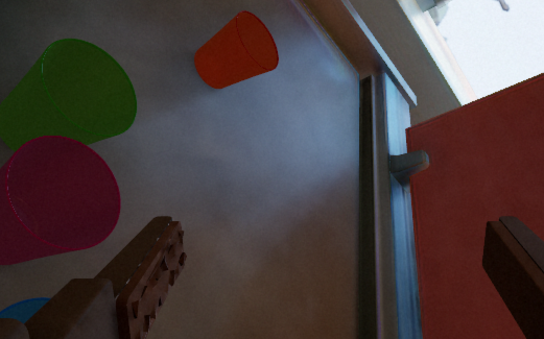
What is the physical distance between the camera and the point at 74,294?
8.4 centimetres

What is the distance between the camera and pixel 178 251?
0.396ft

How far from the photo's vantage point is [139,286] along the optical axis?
3.77 inches

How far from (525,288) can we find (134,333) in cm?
7.3

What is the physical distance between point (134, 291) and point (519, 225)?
8.3cm

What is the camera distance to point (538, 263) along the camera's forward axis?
0.094 meters

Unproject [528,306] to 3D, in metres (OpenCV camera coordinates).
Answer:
(0.048, 0.026, 0.091)

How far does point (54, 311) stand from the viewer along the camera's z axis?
80mm

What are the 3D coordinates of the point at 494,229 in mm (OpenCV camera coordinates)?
(50, 14, 110)

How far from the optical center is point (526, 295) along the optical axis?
0.092m

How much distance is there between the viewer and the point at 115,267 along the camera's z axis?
0.101 metres

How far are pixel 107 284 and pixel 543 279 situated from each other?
3.06 inches

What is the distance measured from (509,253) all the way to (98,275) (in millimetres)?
81

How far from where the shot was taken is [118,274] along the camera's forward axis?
98 millimetres
